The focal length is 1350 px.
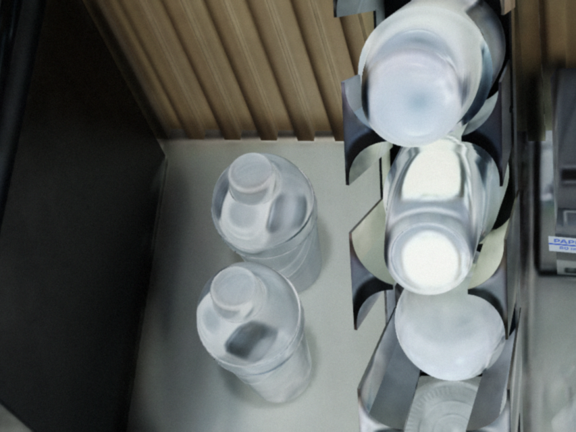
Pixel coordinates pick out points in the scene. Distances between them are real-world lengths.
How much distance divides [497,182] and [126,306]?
39.9 cm

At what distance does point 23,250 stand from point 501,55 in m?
0.40

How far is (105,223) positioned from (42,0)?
223 millimetres

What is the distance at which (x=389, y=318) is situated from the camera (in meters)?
1.12

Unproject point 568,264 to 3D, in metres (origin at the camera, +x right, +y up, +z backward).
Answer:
(0.254, -0.044, -1.223)

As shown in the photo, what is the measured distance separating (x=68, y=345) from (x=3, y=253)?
6.04 inches

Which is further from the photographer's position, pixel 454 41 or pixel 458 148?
pixel 458 148

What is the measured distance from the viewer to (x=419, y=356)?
105.1cm

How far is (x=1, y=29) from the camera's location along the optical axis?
1022mm

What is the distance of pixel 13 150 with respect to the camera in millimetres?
1012

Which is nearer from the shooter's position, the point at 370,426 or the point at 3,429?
the point at 370,426

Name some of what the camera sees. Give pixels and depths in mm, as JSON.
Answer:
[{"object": "translucent shaker", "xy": [283, 383], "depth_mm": 1195}]

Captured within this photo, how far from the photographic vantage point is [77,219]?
1140mm

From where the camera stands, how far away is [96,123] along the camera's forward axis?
3.884 ft

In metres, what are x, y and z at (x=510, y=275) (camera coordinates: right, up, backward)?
(0.160, -0.043, -0.967)

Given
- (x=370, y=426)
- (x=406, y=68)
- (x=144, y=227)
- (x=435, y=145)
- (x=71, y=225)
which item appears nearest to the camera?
(x=406, y=68)

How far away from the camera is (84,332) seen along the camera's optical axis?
3.788 feet

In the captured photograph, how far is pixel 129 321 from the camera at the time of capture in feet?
4.17
